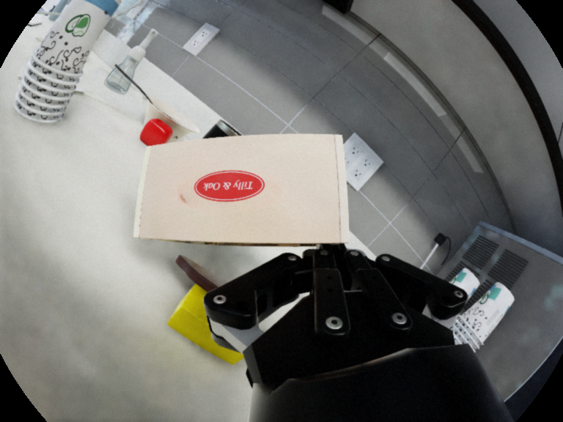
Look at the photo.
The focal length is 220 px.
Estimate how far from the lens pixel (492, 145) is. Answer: 43.0cm
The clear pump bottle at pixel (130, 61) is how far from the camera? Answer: 34.8cm
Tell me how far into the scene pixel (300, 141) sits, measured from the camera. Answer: 11.8cm
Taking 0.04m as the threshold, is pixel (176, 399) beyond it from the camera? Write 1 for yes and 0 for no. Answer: 1
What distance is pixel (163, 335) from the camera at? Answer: 11.8cm
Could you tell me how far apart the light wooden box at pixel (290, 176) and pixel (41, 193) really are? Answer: 20.3cm
